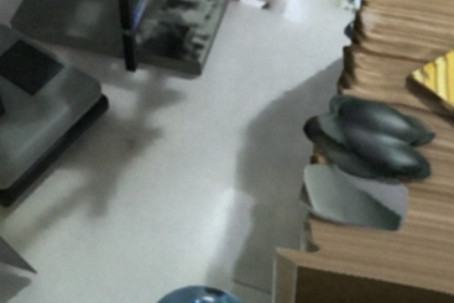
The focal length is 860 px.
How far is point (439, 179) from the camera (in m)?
1.59
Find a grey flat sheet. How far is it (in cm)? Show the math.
Position in the image: (330, 187)
Edge pixels: (301, 185), (408, 210)
Size in pixels = √((408 - 301)² + (210 - 185)²) = 110 px
Actual size ≈ 19.0 cm
Distance = focal length × actual size / size in pixels = 860 × 19.0 / 110 = 148.5 cm
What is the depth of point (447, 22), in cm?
187.9
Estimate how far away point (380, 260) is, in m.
1.50
